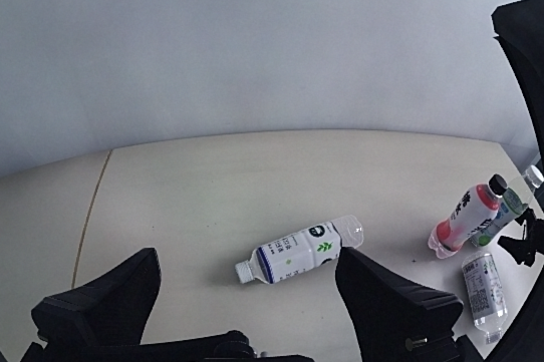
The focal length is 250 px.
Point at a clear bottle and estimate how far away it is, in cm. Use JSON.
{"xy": [339, 235], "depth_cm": 36.2}
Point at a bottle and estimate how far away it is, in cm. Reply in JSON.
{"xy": [478, 280], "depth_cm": 31.6}
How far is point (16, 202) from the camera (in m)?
0.490
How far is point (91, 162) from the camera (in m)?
0.558
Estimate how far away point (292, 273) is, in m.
0.356
